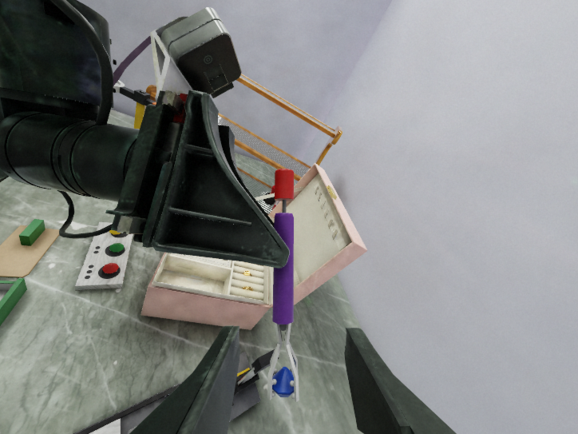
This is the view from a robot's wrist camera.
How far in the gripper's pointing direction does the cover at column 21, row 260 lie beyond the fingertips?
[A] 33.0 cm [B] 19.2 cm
[B]
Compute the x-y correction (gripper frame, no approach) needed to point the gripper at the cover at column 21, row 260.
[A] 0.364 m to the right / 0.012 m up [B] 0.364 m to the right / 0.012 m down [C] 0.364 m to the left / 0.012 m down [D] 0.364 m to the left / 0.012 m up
[C]
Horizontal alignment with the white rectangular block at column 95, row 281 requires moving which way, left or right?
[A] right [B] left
[B]
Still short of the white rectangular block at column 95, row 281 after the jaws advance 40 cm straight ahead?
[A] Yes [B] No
[B]
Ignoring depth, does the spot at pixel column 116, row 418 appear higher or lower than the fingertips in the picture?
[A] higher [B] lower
[B]
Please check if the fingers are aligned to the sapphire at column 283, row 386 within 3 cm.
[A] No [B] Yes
[A]
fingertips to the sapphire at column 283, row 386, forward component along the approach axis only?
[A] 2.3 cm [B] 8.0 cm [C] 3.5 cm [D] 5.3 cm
[C]
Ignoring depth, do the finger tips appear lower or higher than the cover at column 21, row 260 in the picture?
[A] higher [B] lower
[B]
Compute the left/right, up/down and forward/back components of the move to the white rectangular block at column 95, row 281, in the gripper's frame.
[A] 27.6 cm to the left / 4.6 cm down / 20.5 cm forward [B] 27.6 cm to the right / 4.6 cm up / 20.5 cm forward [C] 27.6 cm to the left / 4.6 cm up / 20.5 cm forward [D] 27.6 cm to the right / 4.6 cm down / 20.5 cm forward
[A]
